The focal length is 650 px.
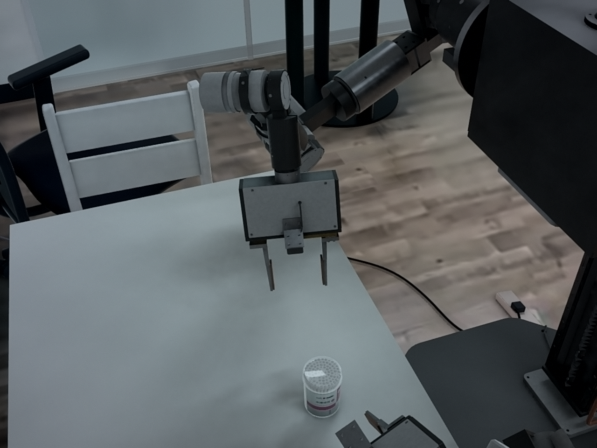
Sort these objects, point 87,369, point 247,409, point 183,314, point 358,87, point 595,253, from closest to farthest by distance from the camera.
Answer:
point 595,253 < point 247,409 < point 87,369 < point 183,314 < point 358,87

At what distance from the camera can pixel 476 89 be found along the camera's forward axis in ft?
3.44

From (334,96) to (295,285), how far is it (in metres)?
0.36

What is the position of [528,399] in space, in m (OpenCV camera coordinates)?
(0.524, 0.399, 1.482)

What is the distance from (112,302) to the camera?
1.15 meters

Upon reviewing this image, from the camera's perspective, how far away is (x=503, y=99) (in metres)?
0.98

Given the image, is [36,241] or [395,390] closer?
[395,390]

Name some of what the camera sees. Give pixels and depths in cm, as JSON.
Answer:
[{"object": "white chair", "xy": [171, 164], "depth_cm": 164.4}]

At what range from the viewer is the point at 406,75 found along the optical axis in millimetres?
1248

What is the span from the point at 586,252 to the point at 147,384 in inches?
26.43

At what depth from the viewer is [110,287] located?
1.18 m

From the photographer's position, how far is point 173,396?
99.3cm

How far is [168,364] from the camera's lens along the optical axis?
1040 mm

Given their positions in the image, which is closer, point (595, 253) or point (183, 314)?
point (595, 253)

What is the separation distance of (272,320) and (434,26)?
616mm

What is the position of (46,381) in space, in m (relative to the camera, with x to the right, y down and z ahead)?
(-0.394, 0.246, 1.018)

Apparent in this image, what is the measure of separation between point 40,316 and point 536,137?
2.811 ft

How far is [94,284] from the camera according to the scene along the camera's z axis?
1182 millimetres
